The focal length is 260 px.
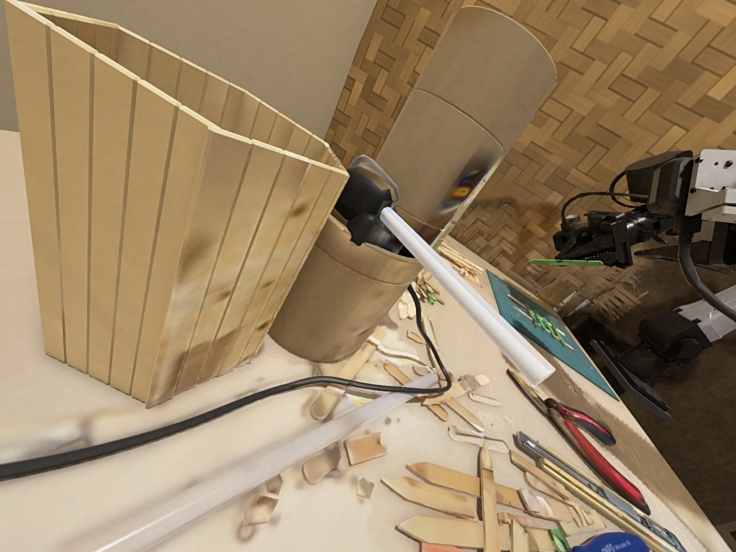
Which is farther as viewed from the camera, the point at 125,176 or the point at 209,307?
the point at 209,307

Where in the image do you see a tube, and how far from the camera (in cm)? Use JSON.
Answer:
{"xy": [443, 152], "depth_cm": 17.4}

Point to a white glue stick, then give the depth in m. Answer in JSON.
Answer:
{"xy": [166, 517], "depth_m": 0.077}

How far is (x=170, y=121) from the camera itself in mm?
53

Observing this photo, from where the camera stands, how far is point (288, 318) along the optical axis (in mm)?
149

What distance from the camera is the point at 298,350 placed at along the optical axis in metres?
0.157

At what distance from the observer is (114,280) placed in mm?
76

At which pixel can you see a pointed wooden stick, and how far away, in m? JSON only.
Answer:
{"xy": [487, 506], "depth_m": 0.140}

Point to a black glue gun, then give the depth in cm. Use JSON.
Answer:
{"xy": [363, 207], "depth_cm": 11.9}

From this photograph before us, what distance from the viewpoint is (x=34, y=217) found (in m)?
0.070

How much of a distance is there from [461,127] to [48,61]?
178 mm

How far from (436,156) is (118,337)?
0.190 m

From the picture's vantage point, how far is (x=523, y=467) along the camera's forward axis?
7.13 inches

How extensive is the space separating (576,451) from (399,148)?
308 millimetres

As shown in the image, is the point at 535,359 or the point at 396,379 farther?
the point at 396,379

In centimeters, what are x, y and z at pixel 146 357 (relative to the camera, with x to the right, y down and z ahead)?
(-7.8, 2.9, 9.0)

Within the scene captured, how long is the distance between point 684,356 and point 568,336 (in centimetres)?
18.2

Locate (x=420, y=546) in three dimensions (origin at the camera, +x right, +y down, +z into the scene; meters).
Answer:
(0.023, 0.120, 0.114)

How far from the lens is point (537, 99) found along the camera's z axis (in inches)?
6.56

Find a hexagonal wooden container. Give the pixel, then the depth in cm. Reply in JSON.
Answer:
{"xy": [125, 140], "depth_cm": 5.6}

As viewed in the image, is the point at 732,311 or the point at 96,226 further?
the point at 732,311

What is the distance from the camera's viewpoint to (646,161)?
43.0cm

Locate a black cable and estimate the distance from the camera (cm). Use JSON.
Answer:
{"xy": [95, 449], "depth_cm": 8.5}
